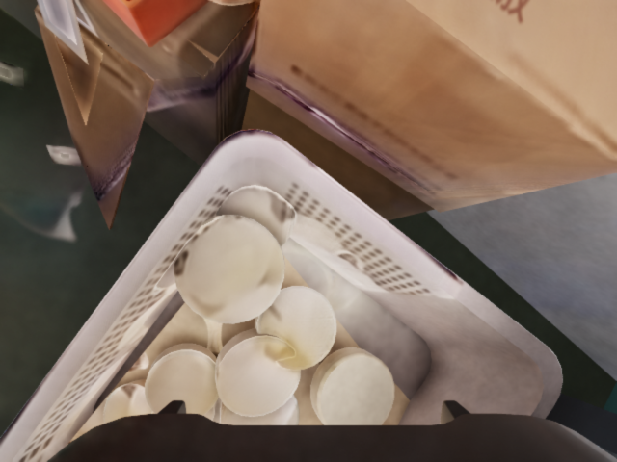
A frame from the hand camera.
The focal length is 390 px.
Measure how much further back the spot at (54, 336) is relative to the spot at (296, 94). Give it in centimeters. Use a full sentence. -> Along the optical axis, the spot at (54, 336) is offset behind the spot at (296, 94) by 33.8 cm.
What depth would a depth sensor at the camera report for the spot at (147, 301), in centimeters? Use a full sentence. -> The range from the camera to the spot at (147, 301) is 32.0 cm.
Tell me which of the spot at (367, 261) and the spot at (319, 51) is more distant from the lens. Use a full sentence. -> Of the spot at (367, 261) and the spot at (319, 51), the camera is farther from the spot at (367, 261).
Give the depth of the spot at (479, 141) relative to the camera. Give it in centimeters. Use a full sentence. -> The spot at (479, 141) sits 27.9 cm from the camera.
